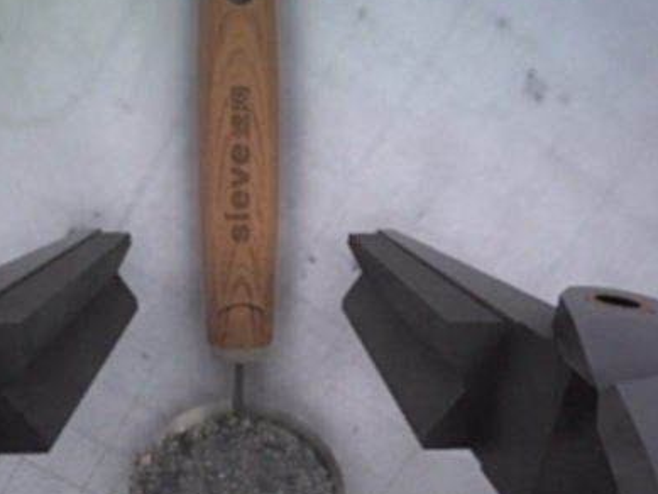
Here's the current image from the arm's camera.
I want to know how far the mesh strainer near (222, 87) is from point (141, 257). (Unit: inches) about 2.2in
Can you measure point (117, 107) to point (405, 230) in inches? about 3.7in
From this vantage point, how far off is point (141, 257) in inches? about 4.7in
is the mesh strainer near (222, 87) more distant from the lens than point (117, 325)
Answer yes or no. yes
How far away does point (374, 395) sit from the point where this was shot in inches? about 5.5in
Which one is deeper in the image, point (246, 131) or point (405, 230)? point (405, 230)
